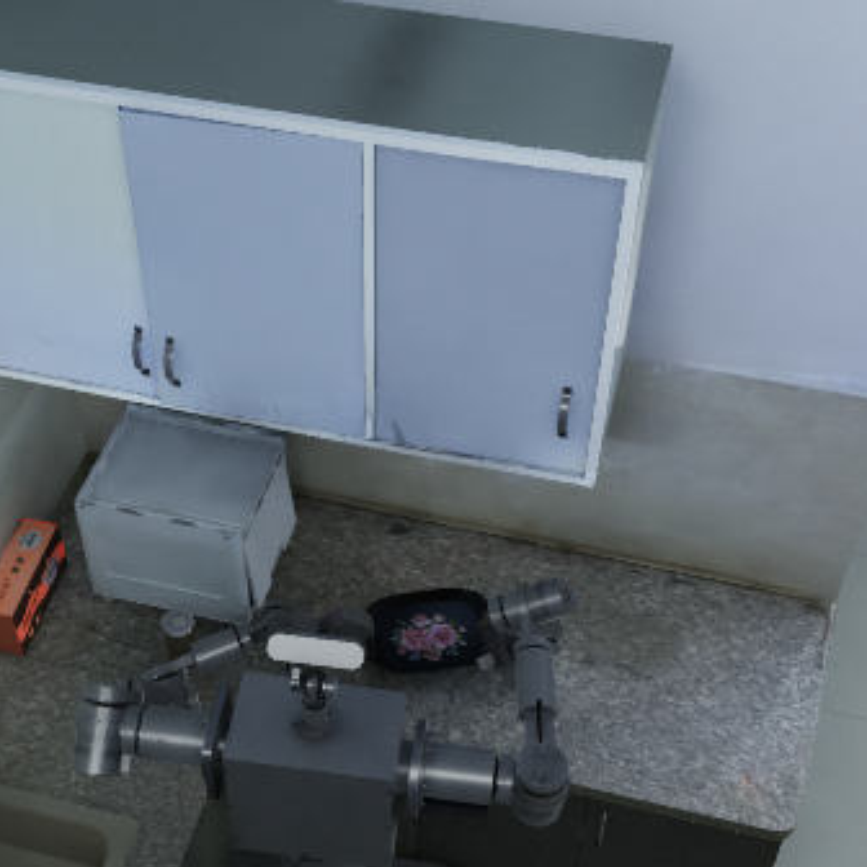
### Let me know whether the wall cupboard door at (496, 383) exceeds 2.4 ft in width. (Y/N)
N

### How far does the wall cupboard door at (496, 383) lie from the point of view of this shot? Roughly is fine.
approx. 8 ft

